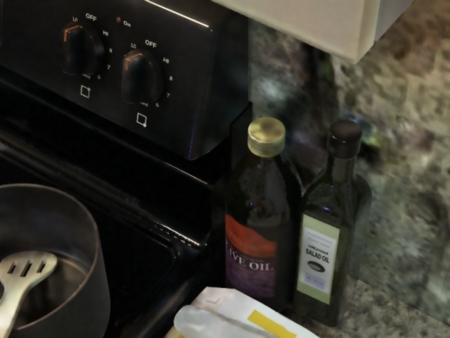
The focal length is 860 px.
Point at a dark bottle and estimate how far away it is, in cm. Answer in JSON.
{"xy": [330, 255], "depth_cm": 86.1}
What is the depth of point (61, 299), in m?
0.896
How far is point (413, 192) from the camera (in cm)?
85.4
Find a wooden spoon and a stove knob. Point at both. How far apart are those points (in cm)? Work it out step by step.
Wooden spoon: at (23, 284), depth ≈ 83.7 cm
Stove knob: at (81, 55), depth ≈ 84.3 cm
Gap in the image plane ≈ 23.0 cm
Depth gap = 84.3 − 83.7 = 0.6 cm
Straight-line distance = √(gap in the image plane² + depth gap²) = √(23.0² + 0.6²) = 23.0 cm
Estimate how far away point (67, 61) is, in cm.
83.6
